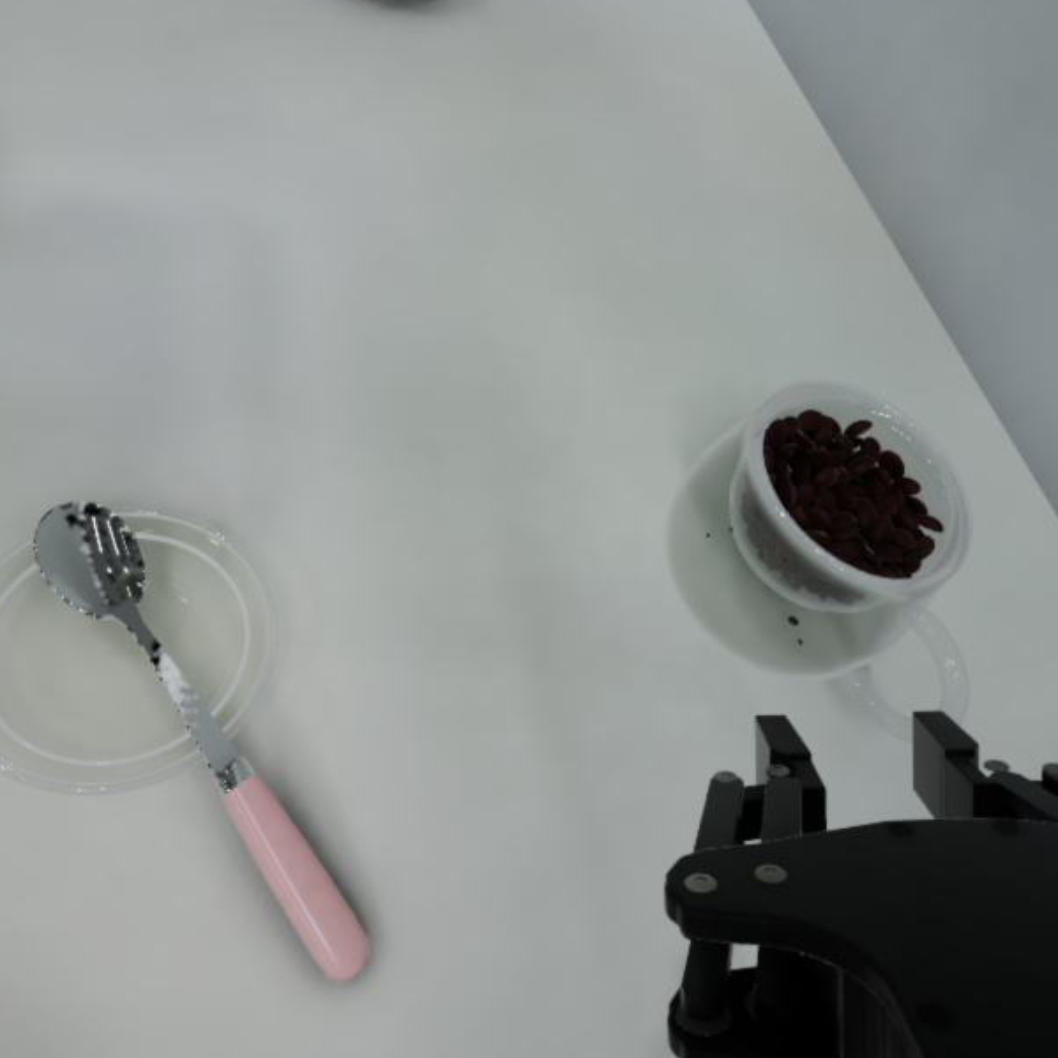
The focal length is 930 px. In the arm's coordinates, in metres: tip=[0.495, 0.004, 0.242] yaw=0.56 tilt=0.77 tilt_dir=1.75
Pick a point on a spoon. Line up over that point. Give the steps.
Spoon: at (99, 567)
Where the gripper would land: (613, 892)
Gap right in the picture ≈ -0.176 m
Gap up in the picture ≈ 0.077 m
Picture right, in the arm's axes = (cos(yaw), sin(yaw)) = (cos(0.56), sin(0.56)) = (0.847, 0.531)
Picture up, in the arm's axes = (-sin(yaw), cos(yaw)) = (-0.531, 0.847)
Move = gap right · picture right + gap up · picture up = -0.176 · (0.847, 0.531) + 0.077 · (-0.531, 0.847) = (-0.190, -0.028) m
Goal = tip + move = (0.495, 0.004) + (-0.190, -0.028) = (0.305, -0.024) m
Length of the move = √((-0.190)² + (-0.028)²) = 0.192 m
Lined up before the move (within 0.02 m)? 0.192 ≥ 0.02, so no
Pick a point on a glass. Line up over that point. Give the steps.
Glass: at (751, 536)
Where the gripper would land: (613, 892)
Gap right in the picture ≈ 0.031 m
Gap up in the picture ≈ 0.104 m
Picture right, in the arm's axes = (cos(yaw), sin(yaw)) = (cos(0.56), sin(0.56)) = (0.847, 0.531)
Picture up, in the arm's axes = (-sin(yaw), cos(yaw)) = (-0.531, 0.847)
Move = gap right · picture right + gap up · picture up = 0.031 · (0.847, 0.531) + 0.104 · (-0.531, 0.847) = (-0.029, 0.105) m
Goal = tip + move = (0.495, 0.004) + (-0.029, 0.105) = (0.466, 0.109) m
Length of the move = √((-0.029)² + 0.105²) = 0.109 m
Lined up before the move (within 0.02 m)? 0.109 ≥ 0.02, so no
